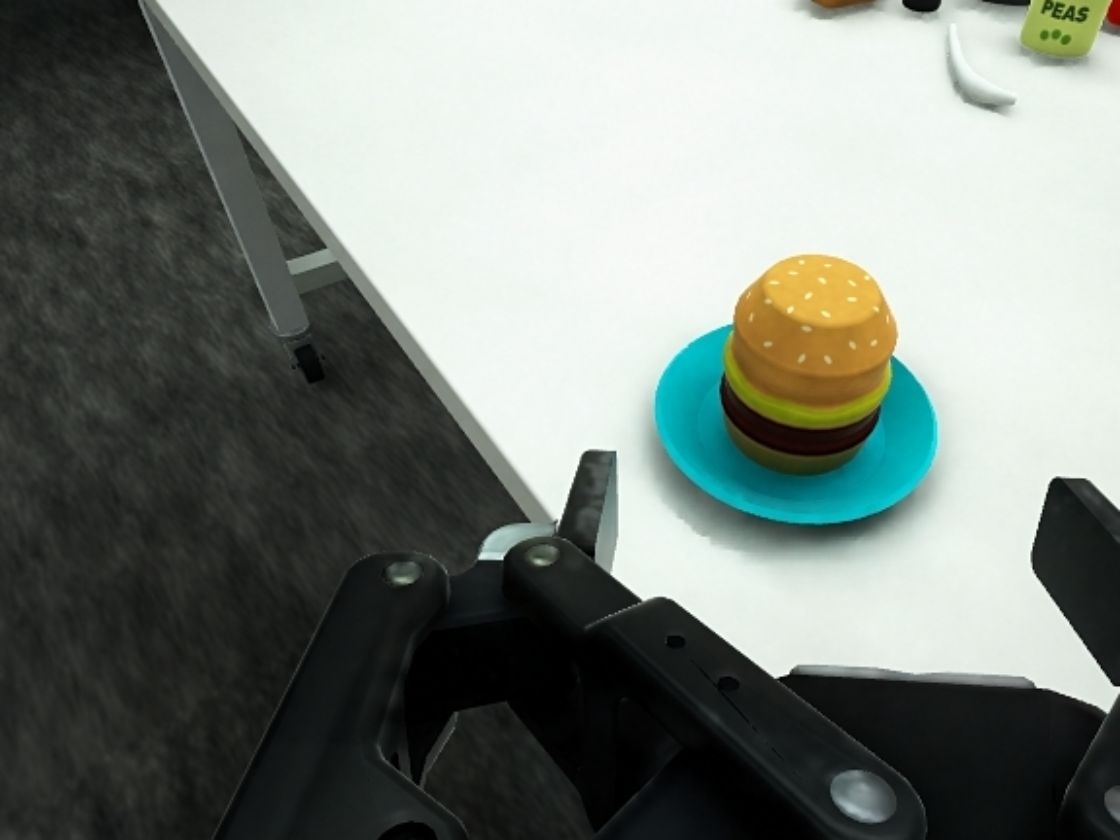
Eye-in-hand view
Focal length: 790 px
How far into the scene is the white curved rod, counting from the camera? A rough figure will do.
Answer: 0.47 metres.
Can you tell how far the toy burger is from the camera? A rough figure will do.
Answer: 0.22 metres.
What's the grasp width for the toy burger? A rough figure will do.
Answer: 0.05 metres.
